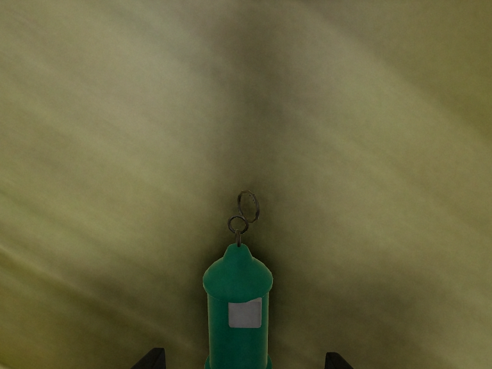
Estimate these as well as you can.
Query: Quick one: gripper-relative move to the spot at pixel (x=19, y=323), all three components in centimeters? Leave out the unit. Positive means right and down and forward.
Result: -6.9, -0.2, 1.5
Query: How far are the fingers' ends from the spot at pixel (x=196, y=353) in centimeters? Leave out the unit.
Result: 2.3
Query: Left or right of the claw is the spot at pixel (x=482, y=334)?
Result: right
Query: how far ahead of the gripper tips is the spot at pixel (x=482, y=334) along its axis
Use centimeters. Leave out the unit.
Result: 1.5
